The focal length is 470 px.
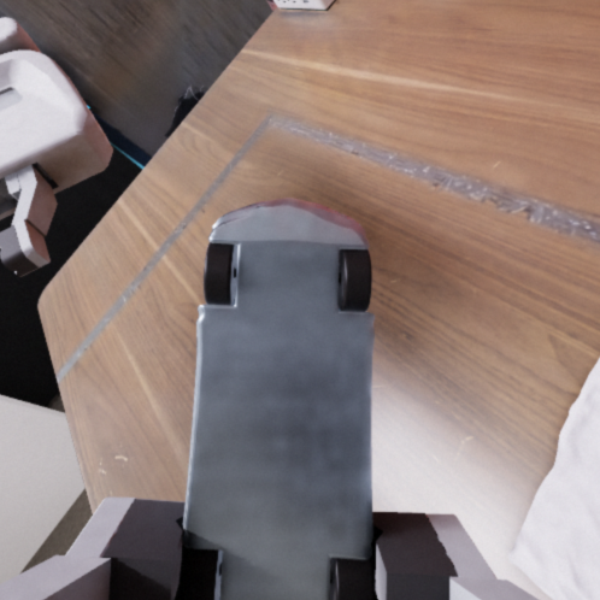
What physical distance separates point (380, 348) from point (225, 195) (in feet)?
1.029

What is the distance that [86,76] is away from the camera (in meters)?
1.568

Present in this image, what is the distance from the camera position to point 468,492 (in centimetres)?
33.7

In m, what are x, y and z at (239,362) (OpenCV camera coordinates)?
(-0.010, 0.008, 0.075)

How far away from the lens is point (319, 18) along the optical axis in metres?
0.652

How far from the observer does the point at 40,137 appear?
211 millimetres

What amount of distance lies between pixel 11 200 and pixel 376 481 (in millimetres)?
301

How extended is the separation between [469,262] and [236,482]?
0.346 metres

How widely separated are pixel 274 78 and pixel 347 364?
67.9cm

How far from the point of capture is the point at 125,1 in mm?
1506

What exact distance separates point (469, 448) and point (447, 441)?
0.047ft

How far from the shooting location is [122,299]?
0.642 m

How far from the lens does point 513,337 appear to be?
350mm

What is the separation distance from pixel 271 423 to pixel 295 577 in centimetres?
2.2

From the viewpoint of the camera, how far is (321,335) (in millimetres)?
75

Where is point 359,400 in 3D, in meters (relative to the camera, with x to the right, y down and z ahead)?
(0.008, 0.013, 0.077)

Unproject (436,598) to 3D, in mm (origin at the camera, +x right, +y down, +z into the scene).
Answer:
(17, 36, 73)

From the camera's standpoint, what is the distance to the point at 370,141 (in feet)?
1.623
